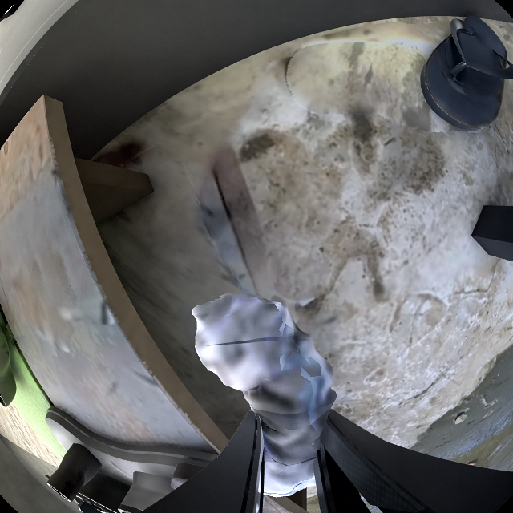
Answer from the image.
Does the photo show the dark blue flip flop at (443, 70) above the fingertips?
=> Yes
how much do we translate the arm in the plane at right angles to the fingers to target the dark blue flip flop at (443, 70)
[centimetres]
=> Right 20.1 cm, up 26.2 cm
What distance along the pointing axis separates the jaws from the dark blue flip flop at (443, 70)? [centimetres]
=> About 10.5 cm
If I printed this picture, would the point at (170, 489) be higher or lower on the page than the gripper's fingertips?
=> Lower
